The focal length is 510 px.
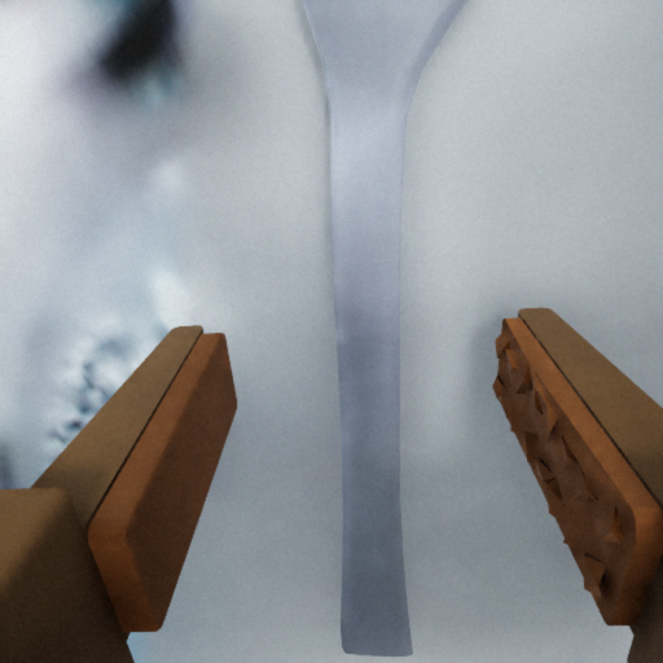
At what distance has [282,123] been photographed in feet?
0.235

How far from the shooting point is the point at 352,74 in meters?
0.061

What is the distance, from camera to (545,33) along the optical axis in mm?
61

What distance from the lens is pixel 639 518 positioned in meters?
0.036

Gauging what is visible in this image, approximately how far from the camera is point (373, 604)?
0.331ft

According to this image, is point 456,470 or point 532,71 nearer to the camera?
point 532,71

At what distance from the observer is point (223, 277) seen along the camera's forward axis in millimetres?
81

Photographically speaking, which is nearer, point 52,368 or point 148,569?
point 148,569

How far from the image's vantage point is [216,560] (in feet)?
0.334

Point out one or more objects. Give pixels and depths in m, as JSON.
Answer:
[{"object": "fork", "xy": [352, 35], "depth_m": 0.060}]

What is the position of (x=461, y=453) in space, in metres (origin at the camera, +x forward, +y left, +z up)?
(0.090, -0.023, -0.021)

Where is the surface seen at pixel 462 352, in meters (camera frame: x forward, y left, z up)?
(0.083, -0.021, -0.003)

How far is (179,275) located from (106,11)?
1.43 inches

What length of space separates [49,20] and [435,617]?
0.395ft

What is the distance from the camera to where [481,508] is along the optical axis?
93mm

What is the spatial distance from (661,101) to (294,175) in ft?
0.156

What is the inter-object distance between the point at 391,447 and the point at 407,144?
47 mm
